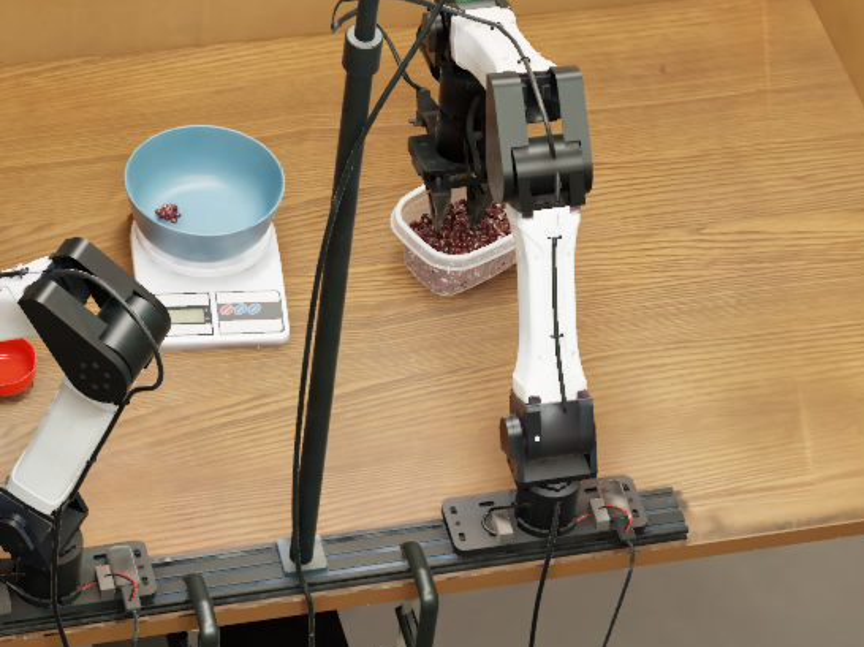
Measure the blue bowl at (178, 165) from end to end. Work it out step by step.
Actual size ≈ 16.3 cm
Endpoints: (126, 193), (283, 193)
Apparent size = 283 - 126 = 157 px
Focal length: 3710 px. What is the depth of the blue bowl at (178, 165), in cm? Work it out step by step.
Depth = focal length × actual size / apparent size = 3710 × 16.3 / 157 = 385.2 cm
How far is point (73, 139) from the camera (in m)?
4.05
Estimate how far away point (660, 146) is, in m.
4.17
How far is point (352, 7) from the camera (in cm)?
422.1
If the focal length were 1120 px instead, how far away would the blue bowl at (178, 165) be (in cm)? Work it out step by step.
Depth = focal length × actual size / apparent size = 1120 × 16.3 / 157 = 116.3 cm
